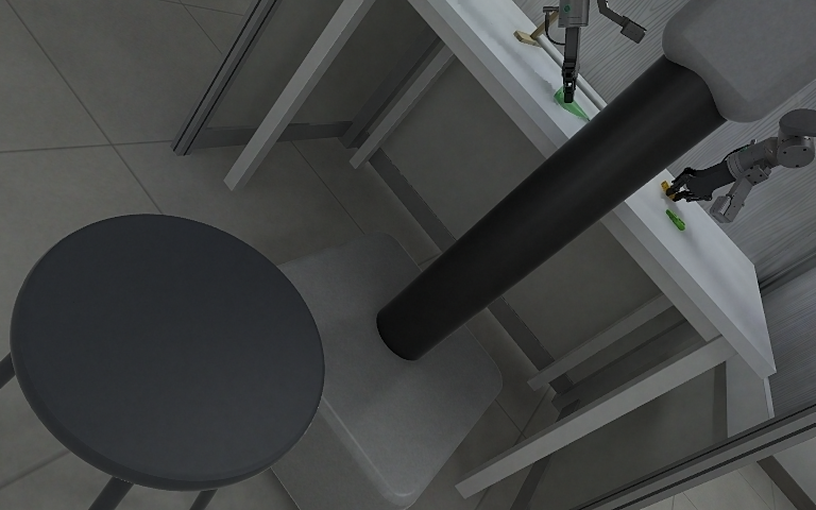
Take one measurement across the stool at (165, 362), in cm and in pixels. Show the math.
Actual size: about 30.1 cm
Endpoints: (71, 232), (249, 478)
Size in pixels = sqrt((249 - 71)^2 + (478 - 232)^2) = 304 px
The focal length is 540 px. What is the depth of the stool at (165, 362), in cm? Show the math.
Distance = focal length * actual size / size in pixels = 540 * 30.1 / 304 = 53.5 cm
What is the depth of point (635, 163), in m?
0.780
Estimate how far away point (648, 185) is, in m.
1.179
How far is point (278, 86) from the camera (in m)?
1.459
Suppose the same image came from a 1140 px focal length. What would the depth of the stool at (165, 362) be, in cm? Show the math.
Distance = focal length * actual size / size in pixels = 1140 * 30.1 / 304 = 112.9 cm
